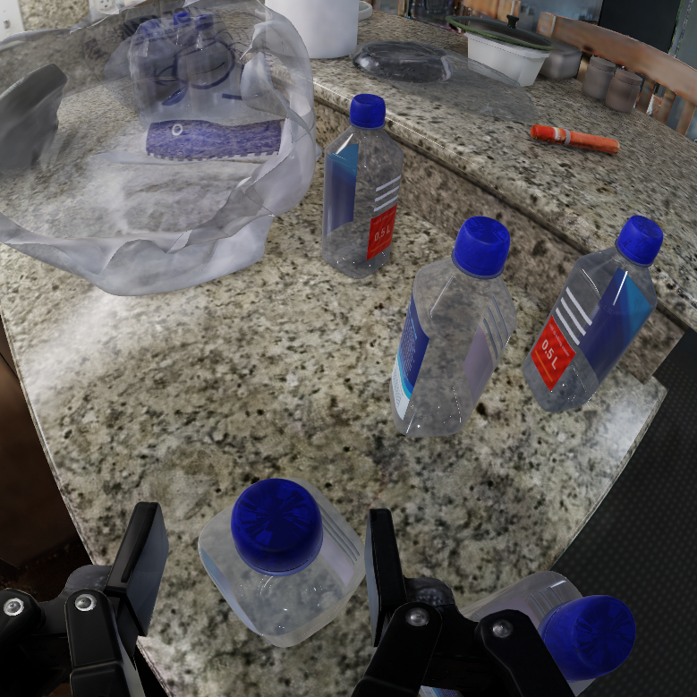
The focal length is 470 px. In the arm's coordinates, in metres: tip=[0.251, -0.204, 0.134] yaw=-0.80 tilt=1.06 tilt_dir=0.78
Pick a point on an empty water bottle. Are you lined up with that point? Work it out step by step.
Empty water bottle: pixel (443, 317)
Going straight down, the gripper lands at: (283, 596)
Error right in the picture ≈ 0.091 m
Error up in the picture ≈ 0.129 m
Picture right, in the arm's axes = (cos(yaw), sin(yaw)) = (cos(-0.80), sin(-0.80)) = (0.697, -0.717)
Picture up, in the arm's axes = (-sin(yaw), cos(yaw)) = (0.717, 0.697)
Move = error right × picture right + error up × picture up = 0.091 × (0.697, -0.717) + 0.129 × (0.717, 0.697) = (0.156, 0.025) m
New position = tip + move = (0.251, -0.204) + (0.156, 0.025) = (0.407, -0.179) m
Distance to move = √(0.156² + 0.025²) = 0.158 m
Lined up (within 0.02 m)? 0.158 ≥ 0.02, so no
